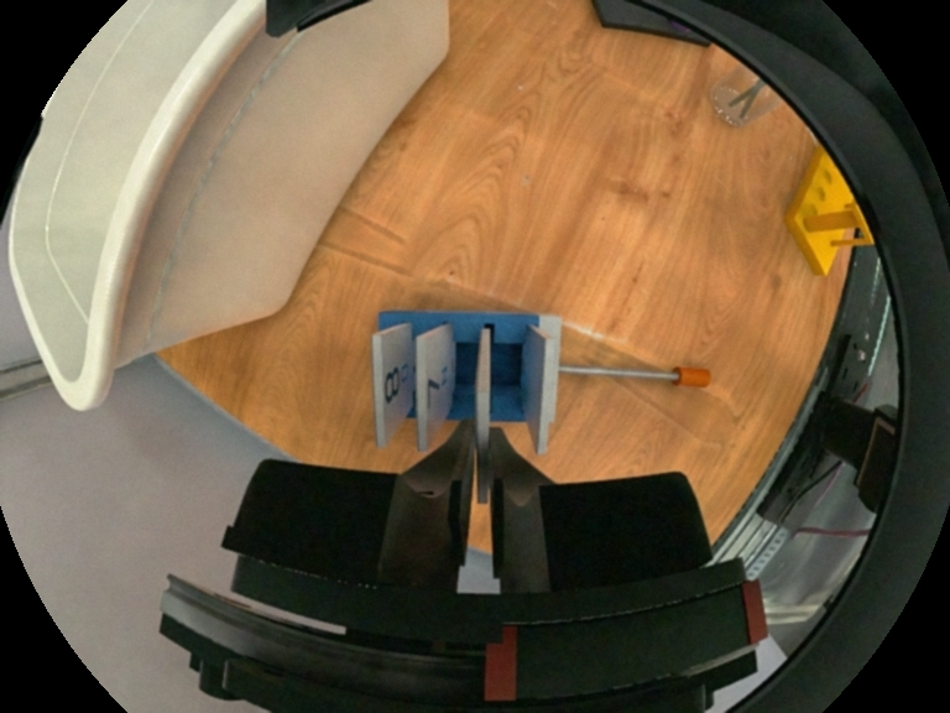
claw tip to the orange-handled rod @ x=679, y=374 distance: 176 millimeters.
